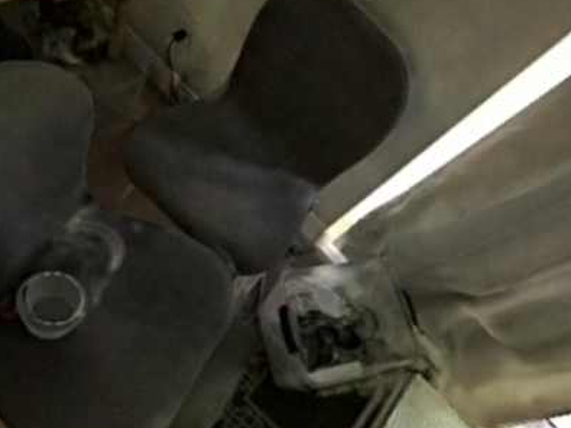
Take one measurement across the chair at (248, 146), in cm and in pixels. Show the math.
True size ≈ 61.8 cm
Endpoints: (179, 226), (364, 14)
Apparent size = √((364 − 179)² + (226 − 14)²) = 281 px
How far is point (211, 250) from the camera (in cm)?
96.2
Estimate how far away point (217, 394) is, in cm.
132.4
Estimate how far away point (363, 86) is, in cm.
104.9
